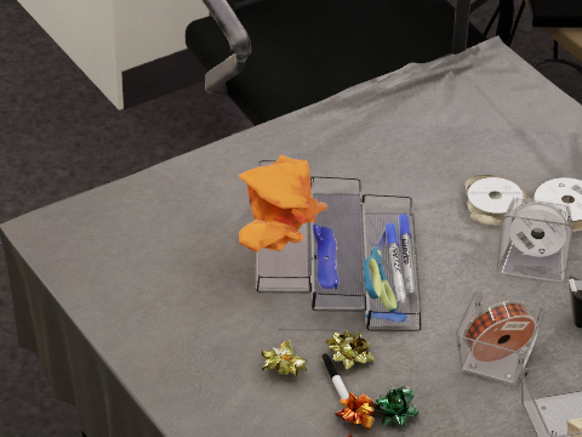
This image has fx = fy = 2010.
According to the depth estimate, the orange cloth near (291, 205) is 2.81m from the camera.
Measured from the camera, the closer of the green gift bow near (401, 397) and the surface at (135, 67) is the green gift bow near (401, 397).
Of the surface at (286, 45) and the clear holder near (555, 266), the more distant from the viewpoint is the surface at (286, 45).
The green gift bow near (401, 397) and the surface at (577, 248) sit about 0.43m from each other.
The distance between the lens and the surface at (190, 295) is 2.85m.
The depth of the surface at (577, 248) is 2.94m.
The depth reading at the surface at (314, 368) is 2.74m.
